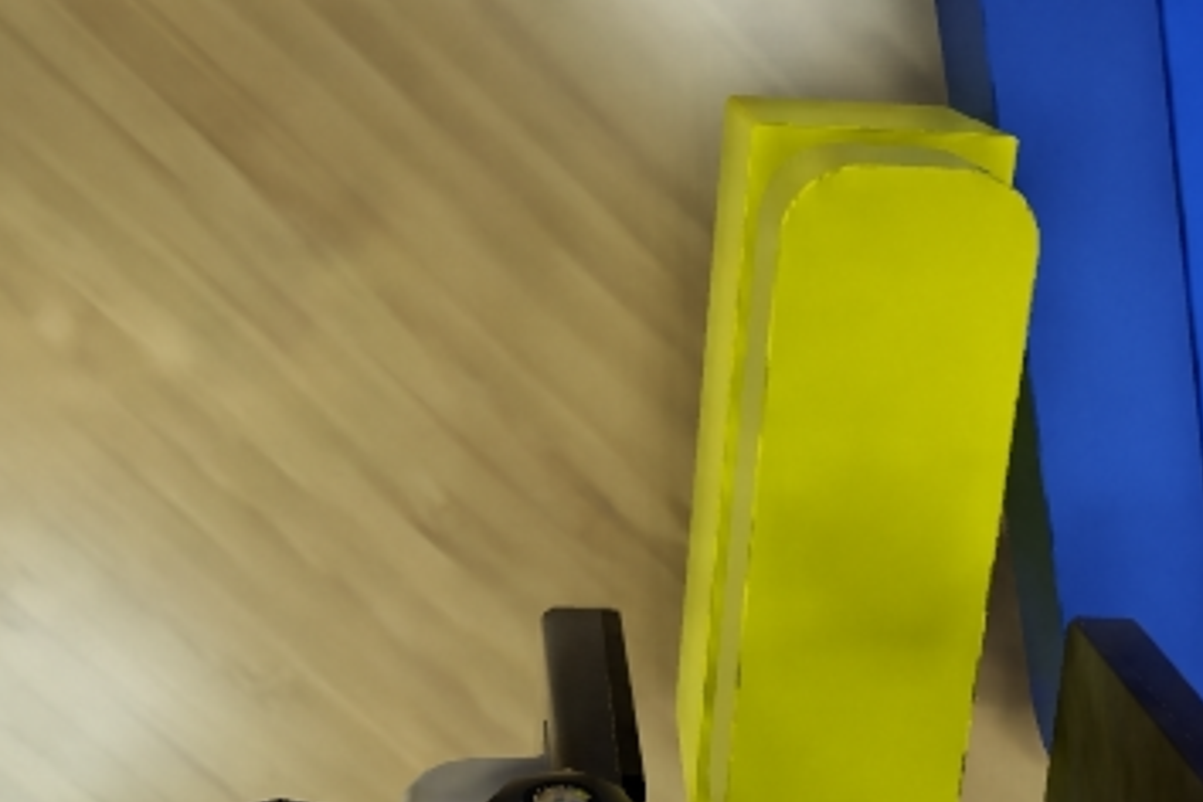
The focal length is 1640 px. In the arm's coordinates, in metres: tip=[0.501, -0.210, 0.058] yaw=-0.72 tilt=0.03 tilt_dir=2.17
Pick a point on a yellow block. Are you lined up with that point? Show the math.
Yellow block: pixel (817, 660)
Spot straight below the gripper: (808, 620)
Gap right in the picture ~ 0.002 m
Gap up in the picture ~ -0.005 m
Picture right, in the arm's axes = (cos(yaw), sin(yaw)) = (cos(-0.72), sin(-0.72)) = (0.752, -0.659)
Picture up, in the arm's axes = (-sin(yaw), cos(yaw)) = (0.659, 0.752)
Move = gap right * picture right + gap up * picture up = 0.002 * (0.752, -0.659) + (-0.005) * (0.659, 0.752) = (-0.002, -0.005) m
New position = tip + move = (0.501, -0.210) + (-0.002, -0.005) = (0.499, -0.215) m
Length of the move = sqrt((-0.002)**2 + (-0.005)**2) = 0.005 m
Lined up (within 0.02 m)? 0.005 < 0.02, so yes
